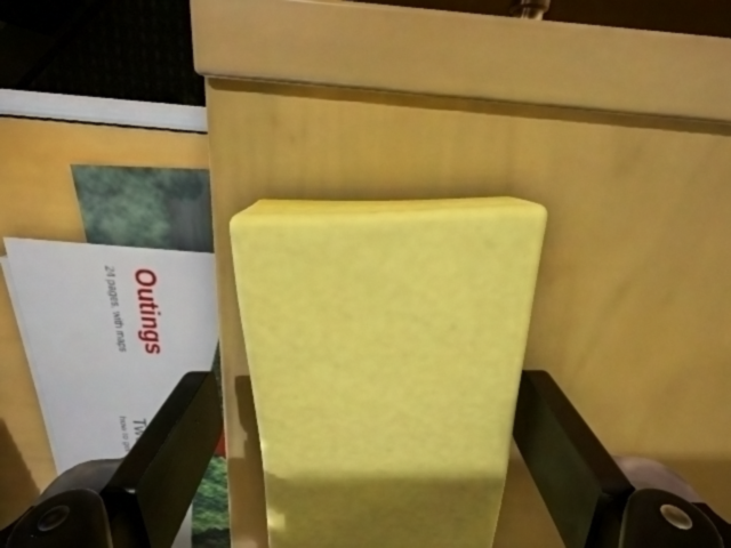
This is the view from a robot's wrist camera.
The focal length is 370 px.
Estimate how much forward motion is left before the fingertips draw even with point (32, 158). [meters] Number only.
=> 0.040
Estimate how much forward motion is left before the fingertips draw even with point (137, 104). [meters] Number only.
=> 0.040
Estimate how much forward motion is left before the fingertips draw even with point (53, 214). [meters] Number only.
=> 0.040
